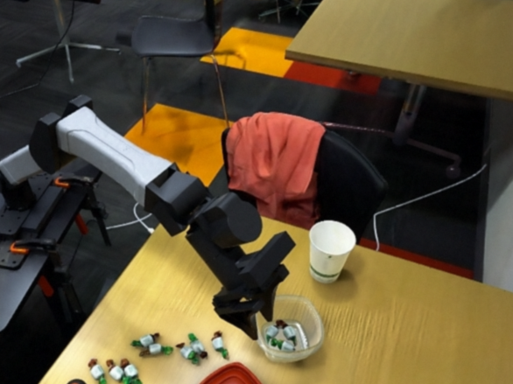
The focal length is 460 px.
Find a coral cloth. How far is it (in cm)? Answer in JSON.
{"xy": [291, 145], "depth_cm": 119.5}
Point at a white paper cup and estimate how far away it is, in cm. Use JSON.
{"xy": [327, 260], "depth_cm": 88.2}
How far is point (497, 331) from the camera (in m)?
0.861
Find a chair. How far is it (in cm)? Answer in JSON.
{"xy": [183, 43], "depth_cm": 238.4}
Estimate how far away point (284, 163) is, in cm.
120.3
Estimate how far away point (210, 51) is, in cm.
225.5
